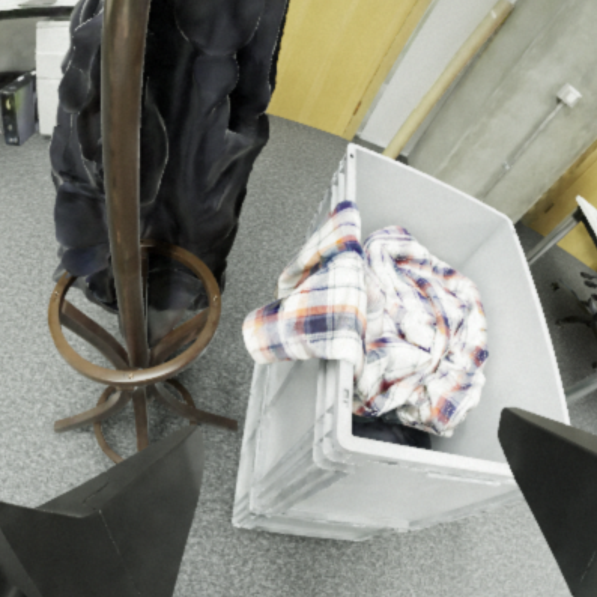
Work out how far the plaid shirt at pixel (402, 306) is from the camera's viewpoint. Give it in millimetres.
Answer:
673 millimetres
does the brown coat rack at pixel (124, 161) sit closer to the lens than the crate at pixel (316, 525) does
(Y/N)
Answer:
Y
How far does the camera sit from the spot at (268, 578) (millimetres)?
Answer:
842 millimetres
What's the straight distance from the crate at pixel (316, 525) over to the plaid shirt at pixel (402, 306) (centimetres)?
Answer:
55.9 centimetres
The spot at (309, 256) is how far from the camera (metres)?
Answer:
0.567 metres
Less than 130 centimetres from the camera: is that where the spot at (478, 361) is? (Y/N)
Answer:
Y
